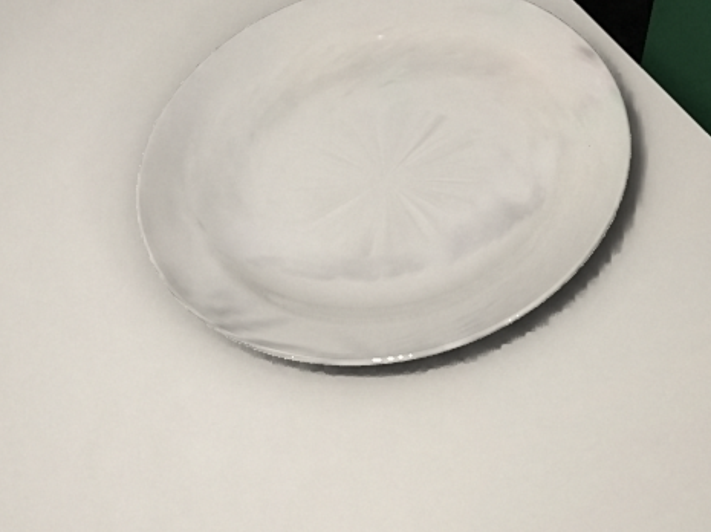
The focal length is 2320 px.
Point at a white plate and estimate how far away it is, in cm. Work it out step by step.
Pixel: (490, 116)
Endpoints: (147, 250), (620, 93)
Size in pixels = sqrt((620 - 147)^2 + (250 - 93)^2) = 498 px
Actual size ≈ 26.0 cm
Depth = focal length * actual size / size in pixels = 2320 * 26.0 / 498 = 121.1 cm
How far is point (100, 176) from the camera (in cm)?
126.7
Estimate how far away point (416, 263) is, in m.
1.182
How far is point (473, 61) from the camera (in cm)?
126.1
